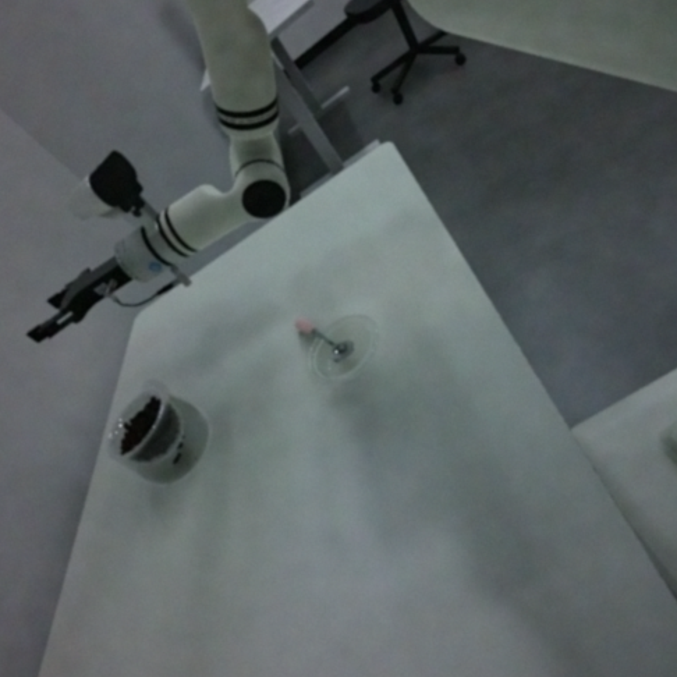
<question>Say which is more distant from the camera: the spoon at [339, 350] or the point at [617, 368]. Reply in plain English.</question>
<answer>The point at [617, 368] is farther.</answer>
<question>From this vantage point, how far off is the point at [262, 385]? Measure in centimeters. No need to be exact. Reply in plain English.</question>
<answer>Looks like 57 cm.</answer>
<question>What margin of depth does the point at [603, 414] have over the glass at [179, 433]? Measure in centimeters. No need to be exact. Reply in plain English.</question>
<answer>25 cm, approximately.</answer>
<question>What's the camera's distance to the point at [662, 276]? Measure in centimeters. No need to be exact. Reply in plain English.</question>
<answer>Depth: 118 cm.</answer>
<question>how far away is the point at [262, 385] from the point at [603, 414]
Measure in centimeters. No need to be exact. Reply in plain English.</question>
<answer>Approximately 57 cm.</answer>
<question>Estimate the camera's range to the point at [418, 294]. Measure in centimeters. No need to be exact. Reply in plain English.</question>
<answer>It's 52 cm away.</answer>
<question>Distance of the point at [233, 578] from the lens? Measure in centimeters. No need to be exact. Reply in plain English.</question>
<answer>It's about 43 cm away.</answer>
